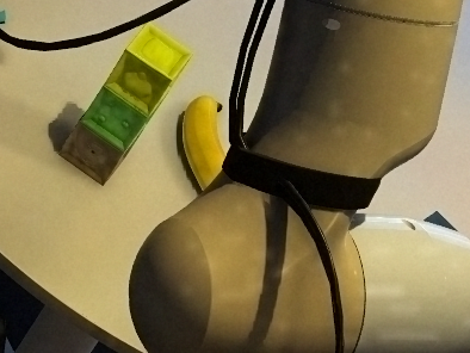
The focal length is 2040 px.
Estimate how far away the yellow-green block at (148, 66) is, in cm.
198.6
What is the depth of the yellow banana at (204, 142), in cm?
209.5
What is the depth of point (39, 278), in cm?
190.8
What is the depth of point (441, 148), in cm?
231.3
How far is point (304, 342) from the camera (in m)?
1.26
